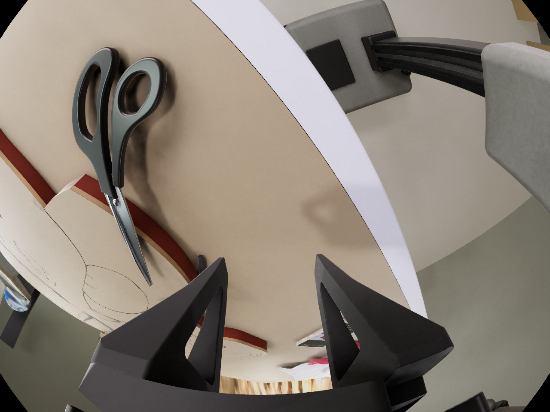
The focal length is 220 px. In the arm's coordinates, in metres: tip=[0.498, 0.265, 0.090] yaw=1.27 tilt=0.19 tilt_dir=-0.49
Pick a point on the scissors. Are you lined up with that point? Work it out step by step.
Scissors: at (94, 146)
Going straight down, the gripper lands at: (272, 180)
Offset right in the image ≈ -0.138 m
Offset up in the image ≈ 0.054 m
Image right, in the arm's axes = (cos(yaw), sin(yaw)) = (cos(1.27), sin(1.27)) = (0.296, 0.955)
Image up, in the arm's axes = (-sin(yaw), cos(yaw)) = (-0.955, 0.296)
Move = offset right × image right + offset up × image up = -0.138 × (0.296, 0.955) + 0.054 × (-0.955, 0.296) = (-0.092, -0.116) m
Goal = tip + move = (0.498, 0.265) + (-0.092, -0.116) = (0.406, 0.149) m
Distance to move = √((-0.092)² + (-0.116)²) = 0.148 m
Lined up (within 0.02 m)? 0.148 ≥ 0.02, so no
